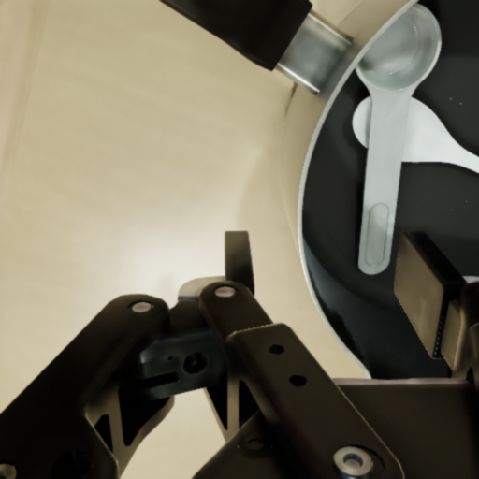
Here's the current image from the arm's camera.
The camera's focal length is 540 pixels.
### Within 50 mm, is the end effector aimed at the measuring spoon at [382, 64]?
no

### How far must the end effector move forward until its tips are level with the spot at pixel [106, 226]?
About 136 mm.

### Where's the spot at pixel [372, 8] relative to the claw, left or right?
The spot at pixel [372, 8]? right.

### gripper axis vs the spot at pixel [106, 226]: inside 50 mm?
no

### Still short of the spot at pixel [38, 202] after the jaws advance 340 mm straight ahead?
no

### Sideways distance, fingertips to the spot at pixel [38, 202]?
Close to 137 mm left.

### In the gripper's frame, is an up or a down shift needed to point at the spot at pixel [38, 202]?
You'd move down.

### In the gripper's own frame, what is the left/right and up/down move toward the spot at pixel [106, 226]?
Go 100 mm left and 44 mm down.

